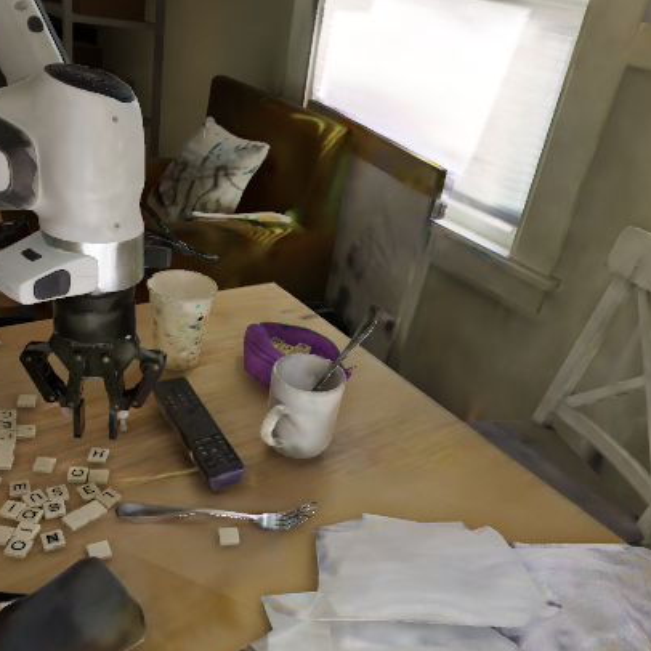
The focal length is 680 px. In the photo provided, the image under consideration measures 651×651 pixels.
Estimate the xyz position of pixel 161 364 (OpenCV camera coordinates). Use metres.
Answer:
(-0.161, 0.039, 0.665)

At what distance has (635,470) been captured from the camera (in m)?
1.288

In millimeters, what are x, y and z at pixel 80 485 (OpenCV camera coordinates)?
(-248, 162, 690)

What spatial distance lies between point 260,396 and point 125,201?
373 mm

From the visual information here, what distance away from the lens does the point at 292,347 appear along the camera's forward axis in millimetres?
963

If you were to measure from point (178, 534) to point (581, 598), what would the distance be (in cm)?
38.2

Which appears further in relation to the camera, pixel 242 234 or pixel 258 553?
pixel 242 234

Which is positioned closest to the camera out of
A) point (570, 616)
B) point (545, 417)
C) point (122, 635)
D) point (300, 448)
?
point (122, 635)

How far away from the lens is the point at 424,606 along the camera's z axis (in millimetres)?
570

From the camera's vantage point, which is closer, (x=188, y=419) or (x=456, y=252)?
(x=188, y=419)

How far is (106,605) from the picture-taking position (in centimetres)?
52.7

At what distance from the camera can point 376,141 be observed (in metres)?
2.009

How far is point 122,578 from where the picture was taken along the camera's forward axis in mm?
600

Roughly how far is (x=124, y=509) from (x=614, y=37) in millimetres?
1395

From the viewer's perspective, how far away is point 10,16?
24.30 inches

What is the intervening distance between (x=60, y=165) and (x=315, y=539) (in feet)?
1.372

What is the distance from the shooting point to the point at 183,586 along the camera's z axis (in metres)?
0.603

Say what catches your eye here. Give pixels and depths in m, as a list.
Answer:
- paper towel (486, 568): 0.633 m
- white patterned cup (194, 294): 0.923 m
